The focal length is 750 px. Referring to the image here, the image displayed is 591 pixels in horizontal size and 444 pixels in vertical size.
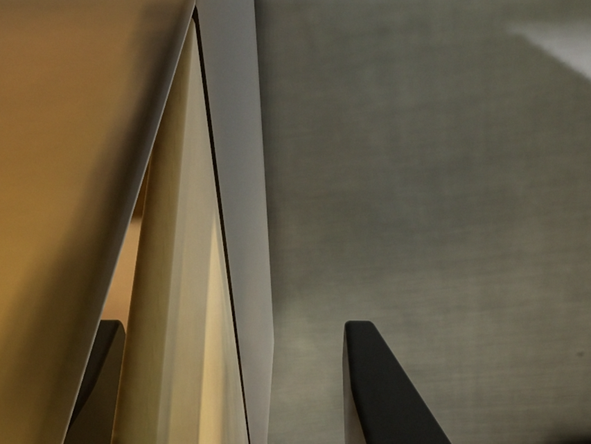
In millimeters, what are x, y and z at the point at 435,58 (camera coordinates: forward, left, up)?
(129, -24, 28)

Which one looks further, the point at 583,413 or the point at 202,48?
the point at 583,413

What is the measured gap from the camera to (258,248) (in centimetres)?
13.3

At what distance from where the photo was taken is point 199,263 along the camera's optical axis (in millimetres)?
64

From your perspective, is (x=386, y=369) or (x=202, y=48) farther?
(x=386, y=369)

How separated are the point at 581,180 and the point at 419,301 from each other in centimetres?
4.9

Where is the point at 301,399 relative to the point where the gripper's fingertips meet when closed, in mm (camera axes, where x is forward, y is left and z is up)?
(104, -11, -34)

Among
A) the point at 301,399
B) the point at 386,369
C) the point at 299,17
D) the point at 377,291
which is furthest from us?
the point at 301,399

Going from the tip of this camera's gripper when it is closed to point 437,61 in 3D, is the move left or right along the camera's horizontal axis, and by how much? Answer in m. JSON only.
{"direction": "right", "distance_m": 0.034}

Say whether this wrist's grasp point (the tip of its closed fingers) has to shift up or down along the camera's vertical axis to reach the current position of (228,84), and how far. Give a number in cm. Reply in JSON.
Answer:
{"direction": "up", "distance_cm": 3.3}

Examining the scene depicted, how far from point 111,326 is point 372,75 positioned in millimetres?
62

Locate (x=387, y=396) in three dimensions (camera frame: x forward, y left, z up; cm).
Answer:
(9.1, -1.1, -2.1)

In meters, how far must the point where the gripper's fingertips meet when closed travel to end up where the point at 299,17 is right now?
0.052

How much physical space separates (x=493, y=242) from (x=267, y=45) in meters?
0.069

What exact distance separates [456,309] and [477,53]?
7.3 cm

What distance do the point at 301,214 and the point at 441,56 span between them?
1.75 inches

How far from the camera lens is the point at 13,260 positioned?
0.121 feet

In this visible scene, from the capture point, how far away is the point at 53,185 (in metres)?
0.042

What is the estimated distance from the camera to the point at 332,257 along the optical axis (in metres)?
0.165

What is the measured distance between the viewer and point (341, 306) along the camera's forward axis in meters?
0.180

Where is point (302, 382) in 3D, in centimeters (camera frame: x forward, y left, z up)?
(20.8, -0.2, -4.5)

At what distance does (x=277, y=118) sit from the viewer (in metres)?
0.137

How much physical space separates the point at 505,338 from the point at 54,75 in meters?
0.161

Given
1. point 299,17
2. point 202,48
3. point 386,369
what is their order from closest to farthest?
point 202,48, point 386,369, point 299,17

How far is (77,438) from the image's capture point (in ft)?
0.295

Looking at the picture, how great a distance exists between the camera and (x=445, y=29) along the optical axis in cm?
12.5

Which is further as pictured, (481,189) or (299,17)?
(481,189)
